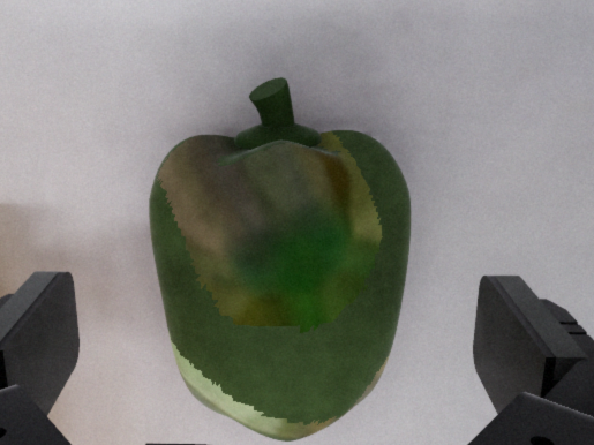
Prompt: What is the depth value of the green vegetable at 328,217, in cm?
Response: The green vegetable at 328,217 appears at a camera distance of 14.6 centimeters.

Prompt: Now find how far the green vegetable at 328,217 is from the spot at pixel 182,20. Report lengths in cm.
Response: distance from the spot at pixel 182,20 to the green vegetable at 328,217 is roughly 7.6 centimeters

Prompt: Between the spot at pixel 579,416 and the spot at pixel 165,379, which is nearer the lens?
Response: From the camera's viewpoint, the closer of the spot at pixel 165,379 and the spot at pixel 579,416 is the spot at pixel 579,416.

Prompt: Estimate the distance from the camera to the spot at pixel 197,300. Report lengths in cm.
Response: The spot at pixel 197,300 appears at a camera distance of 15.5 centimeters.

Prompt: How far does the spot at pixel 182,20 lie from the point of view of this shot, in cm?
Response: In this image, the depth of the spot at pixel 182,20 is roughly 18.5 centimeters.

Prompt: Let me check the distance from the spot at pixel 40,27 to the spot at pixel 197,300. Report lengths in cm.
Response: Measured in 3D, the distance from the spot at pixel 40,27 to the spot at pixel 197,300 is 9.0 centimeters.

Prompt: Is the spot at pixel 586,89 nearer the camera than the spot at pixel 163,216 is?
Response: No.

